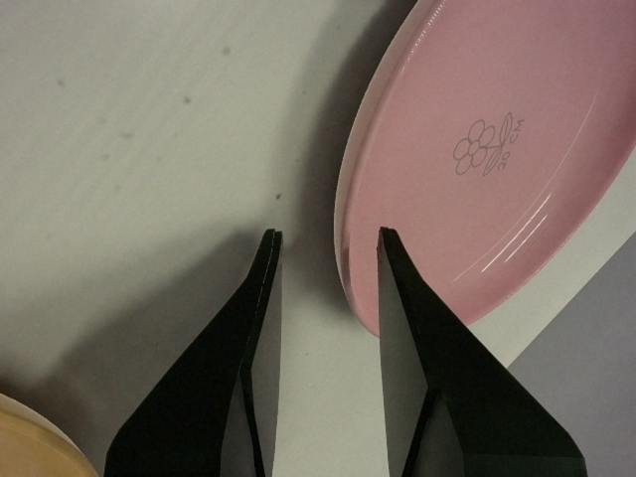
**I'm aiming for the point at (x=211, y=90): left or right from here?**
Left, no doubt.

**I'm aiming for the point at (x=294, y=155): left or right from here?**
Left, no doubt.

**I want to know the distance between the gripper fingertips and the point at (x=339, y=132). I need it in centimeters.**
4.8 centimeters.

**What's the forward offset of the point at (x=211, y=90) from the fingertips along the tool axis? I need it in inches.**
Around 0.2 inches to go.

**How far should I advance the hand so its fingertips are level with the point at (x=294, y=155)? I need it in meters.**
That'd be 0.021 meters.

